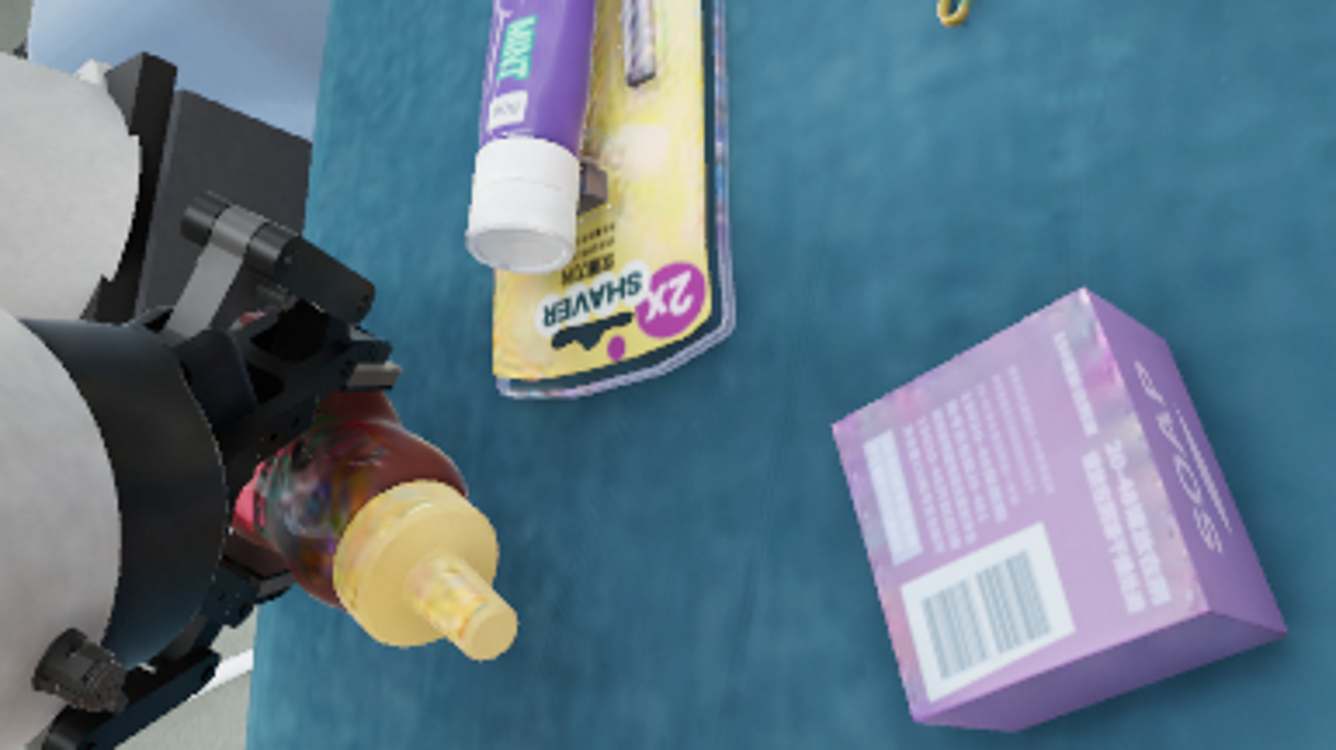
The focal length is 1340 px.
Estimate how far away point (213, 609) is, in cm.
32.8
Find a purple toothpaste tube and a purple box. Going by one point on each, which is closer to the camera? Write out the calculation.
Purple toothpaste tube: pixel (529, 140), depth ≈ 40.6 cm
Purple box: pixel (1032, 585), depth ≈ 26.6 cm
Depths: 26.6 < 40.6
Closer to the camera: purple box
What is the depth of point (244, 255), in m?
0.291
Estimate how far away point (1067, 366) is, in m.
0.270
